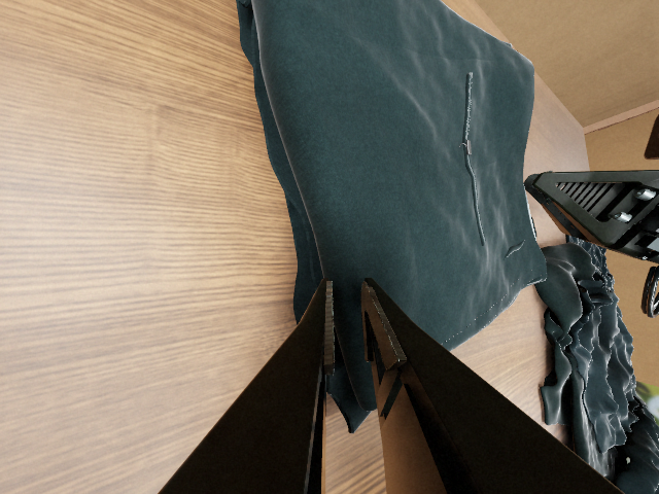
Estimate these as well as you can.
Input: Give the 3D distance separating the point at <189, 102> and the point at <610, 196>. (Unit: cm) Tell me briefly.
Output: Around 34.0 centimetres.
Input: How far back from the lens is the point at <215, 305>? (Unit: cm) Answer in a sentence.
Output: That's 10.9 centimetres.
Input: For this image, determine the depth of the point at <218, 288>. (Unit: cm) Answer in a sentence.
Output: The depth is 11.0 centimetres.
Input: Guess how far the point at <629, 2> is from the lens. (Unit: cm) Tell me briefly.
Output: Looks like 30.6 centimetres.
Input: For this image, is the camera closer to the point at <55, 65> or not, when compared with the point at <605, 383>?
Output: yes
